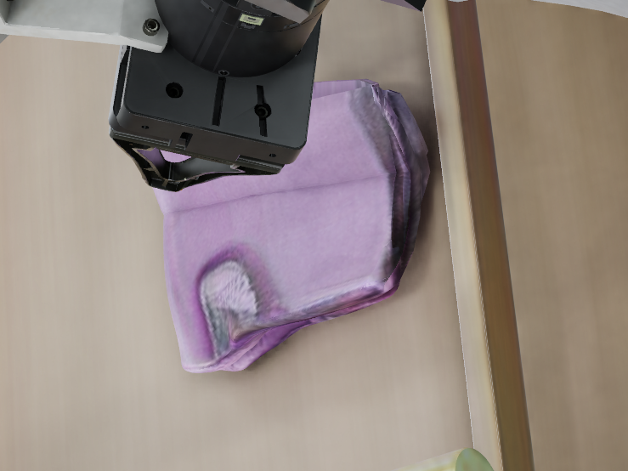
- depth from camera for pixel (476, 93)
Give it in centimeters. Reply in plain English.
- Approximately 97.2 centimetres.
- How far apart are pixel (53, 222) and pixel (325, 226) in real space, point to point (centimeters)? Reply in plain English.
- About 17.8 centimetres apart.
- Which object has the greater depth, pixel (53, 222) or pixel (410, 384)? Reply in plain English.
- Pixel (53, 222) is the farther one.
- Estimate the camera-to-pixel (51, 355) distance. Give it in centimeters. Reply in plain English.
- It's about 107.2 centimetres away.
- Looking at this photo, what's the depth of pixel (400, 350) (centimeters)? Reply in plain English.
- About 96.0 centimetres from the camera.
